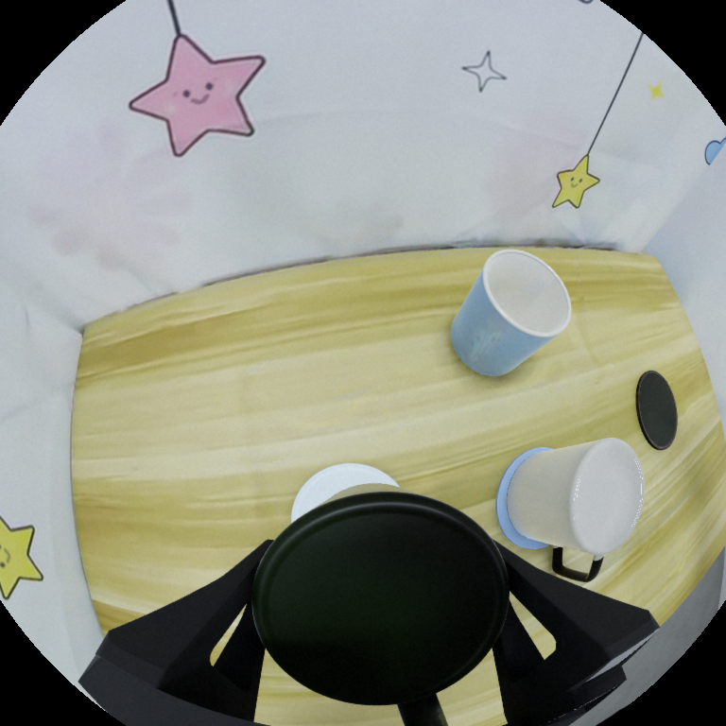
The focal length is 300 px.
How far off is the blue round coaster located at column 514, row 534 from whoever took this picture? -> 8.4 inches.
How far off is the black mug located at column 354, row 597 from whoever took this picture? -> 2.6 inches.
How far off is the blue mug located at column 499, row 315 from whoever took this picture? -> 7.5 inches.
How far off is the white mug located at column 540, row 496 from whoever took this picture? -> 6.9 inches.
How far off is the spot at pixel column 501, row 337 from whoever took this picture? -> 8.1 inches.
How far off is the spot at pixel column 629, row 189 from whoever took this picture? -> 9.8 inches.
